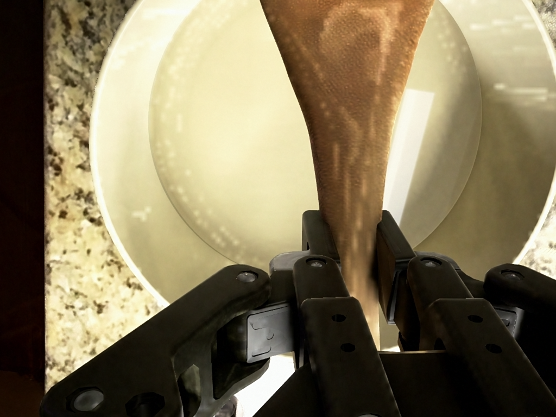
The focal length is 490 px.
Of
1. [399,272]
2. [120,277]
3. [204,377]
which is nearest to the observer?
[204,377]

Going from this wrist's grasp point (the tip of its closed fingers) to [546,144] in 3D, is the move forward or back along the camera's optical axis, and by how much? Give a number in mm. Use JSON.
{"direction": "forward", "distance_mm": 94}

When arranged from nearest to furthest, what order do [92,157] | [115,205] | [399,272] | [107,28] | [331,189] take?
[399,272]
[331,189]
[92,157]
[115,205]
[107,28]

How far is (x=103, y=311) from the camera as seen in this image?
16.31 inches

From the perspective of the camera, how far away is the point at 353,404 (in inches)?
2.96

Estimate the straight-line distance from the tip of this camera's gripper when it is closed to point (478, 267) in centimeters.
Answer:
16.6

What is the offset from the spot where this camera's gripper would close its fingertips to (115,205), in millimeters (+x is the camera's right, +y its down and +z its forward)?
(-113, -11, 100)

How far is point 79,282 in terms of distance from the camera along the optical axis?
40.5 cm

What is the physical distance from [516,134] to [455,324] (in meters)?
0.23

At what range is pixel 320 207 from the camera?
16.2 centimetres

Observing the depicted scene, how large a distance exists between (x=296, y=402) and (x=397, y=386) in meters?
0.02

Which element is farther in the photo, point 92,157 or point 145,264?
point 145,264

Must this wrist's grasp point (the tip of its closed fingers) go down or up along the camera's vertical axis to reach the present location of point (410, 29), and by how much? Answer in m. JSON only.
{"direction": "up", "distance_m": 0.072}

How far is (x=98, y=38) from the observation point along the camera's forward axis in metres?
0.34

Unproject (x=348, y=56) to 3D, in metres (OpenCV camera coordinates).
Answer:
(0.024, -0.052, 0.169)

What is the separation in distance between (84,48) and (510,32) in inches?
10.59

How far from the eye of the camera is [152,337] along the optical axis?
0.319 ft

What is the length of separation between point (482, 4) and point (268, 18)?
150 millimetres

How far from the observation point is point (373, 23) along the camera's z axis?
171mm

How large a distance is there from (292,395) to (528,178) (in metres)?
0.25

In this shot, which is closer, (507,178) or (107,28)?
(507,178)

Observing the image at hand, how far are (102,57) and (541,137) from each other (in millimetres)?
283

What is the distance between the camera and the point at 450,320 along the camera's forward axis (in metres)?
0.10

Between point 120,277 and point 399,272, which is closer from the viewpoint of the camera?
point 399,272

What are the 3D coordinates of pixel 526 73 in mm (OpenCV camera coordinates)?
(134, -73, 266)

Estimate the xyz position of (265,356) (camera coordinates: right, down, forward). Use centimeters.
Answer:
(-0.3, 3.7, 12.4)

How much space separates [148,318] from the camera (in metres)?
0.42
